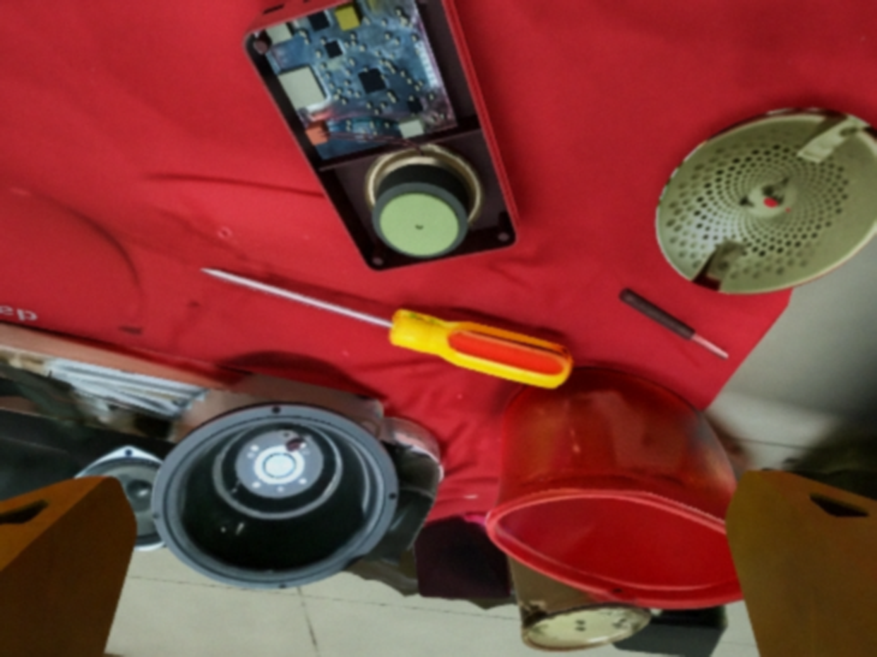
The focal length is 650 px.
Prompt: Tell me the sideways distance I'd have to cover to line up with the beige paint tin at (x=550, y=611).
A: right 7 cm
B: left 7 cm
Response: A

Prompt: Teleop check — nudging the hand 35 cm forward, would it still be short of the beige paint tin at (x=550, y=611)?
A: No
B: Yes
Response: A

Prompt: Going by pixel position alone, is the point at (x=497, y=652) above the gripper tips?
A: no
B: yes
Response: A

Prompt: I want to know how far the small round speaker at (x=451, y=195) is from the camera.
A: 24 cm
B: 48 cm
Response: A

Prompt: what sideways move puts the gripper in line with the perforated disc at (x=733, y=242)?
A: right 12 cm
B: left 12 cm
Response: A

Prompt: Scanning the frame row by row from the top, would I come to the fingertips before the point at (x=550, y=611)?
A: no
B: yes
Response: B

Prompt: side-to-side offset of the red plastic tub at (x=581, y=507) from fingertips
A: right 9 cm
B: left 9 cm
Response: A

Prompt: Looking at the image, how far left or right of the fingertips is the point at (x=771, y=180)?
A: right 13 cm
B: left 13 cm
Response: A

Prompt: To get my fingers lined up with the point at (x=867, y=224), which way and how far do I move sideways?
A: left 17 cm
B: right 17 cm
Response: B

